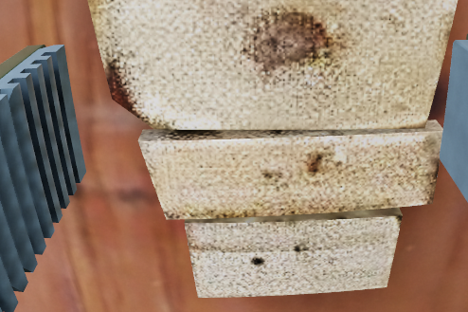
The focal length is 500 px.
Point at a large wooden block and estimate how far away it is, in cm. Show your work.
Pixel: (325, 78)
Edges: (99, 48), (447, 44)
Apparent size = √((447 - 99)² + (48 - 44)²) = 348 px
True size ≈ 10.0 cm
Depth = focal length · true size / apparent size = 500 · 10.0 / 348 = 14.4 cm
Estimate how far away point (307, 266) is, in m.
0.168
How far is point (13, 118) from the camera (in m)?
0.060
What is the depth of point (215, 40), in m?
0.137
